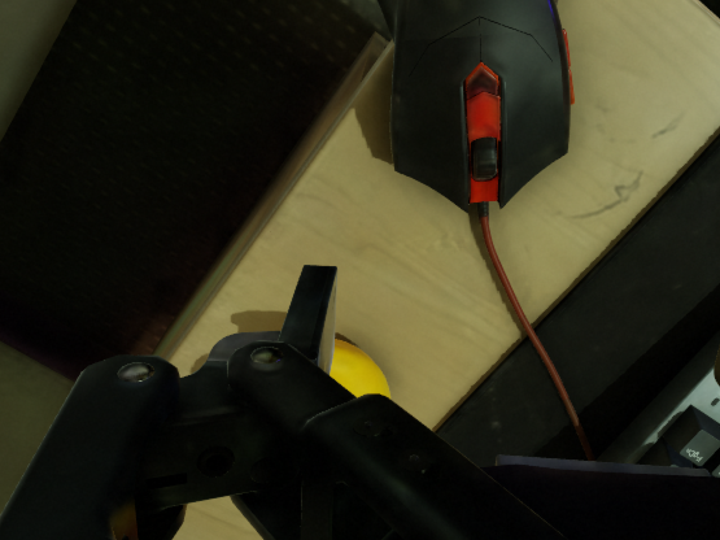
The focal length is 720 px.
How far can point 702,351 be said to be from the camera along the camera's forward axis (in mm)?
311

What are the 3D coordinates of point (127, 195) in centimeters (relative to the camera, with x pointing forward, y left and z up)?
(113.0, 35.4, 11.5)

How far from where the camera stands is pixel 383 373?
13.22 inches

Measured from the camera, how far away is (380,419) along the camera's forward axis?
0.312ft

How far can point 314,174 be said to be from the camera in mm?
296

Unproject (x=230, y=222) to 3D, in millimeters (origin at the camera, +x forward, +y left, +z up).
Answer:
(1140, 200, 74)

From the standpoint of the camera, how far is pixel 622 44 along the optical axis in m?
0.267

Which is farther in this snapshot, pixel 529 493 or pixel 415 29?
pixel 415 29

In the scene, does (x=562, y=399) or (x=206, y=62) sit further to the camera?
(x=206, y=62)

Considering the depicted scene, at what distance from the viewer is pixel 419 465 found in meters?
0.087

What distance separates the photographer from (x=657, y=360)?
0.322 m

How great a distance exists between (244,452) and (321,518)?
0.021m

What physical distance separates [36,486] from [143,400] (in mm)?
19

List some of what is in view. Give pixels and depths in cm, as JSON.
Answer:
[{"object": "mouse", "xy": [454, 134], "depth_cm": 25.6}]

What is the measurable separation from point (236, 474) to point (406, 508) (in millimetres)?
42

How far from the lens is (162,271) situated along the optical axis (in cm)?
118.4

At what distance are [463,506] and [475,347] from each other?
250 millimetres
